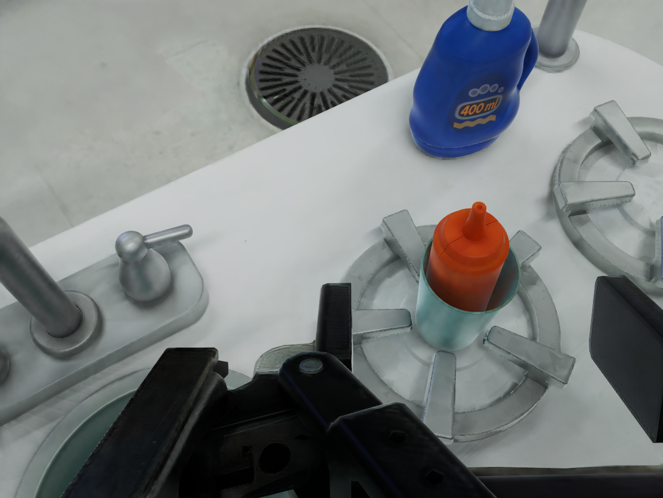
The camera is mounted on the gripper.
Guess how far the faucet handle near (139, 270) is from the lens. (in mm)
~358 mm
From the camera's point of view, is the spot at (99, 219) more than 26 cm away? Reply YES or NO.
YES
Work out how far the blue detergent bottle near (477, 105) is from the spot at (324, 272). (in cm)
~13.8 cm
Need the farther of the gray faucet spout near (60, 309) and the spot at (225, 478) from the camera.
the gray faucet spout near (60, 309)
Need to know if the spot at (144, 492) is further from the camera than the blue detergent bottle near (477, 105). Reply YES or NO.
NO
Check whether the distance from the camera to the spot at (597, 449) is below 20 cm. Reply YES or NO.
NO
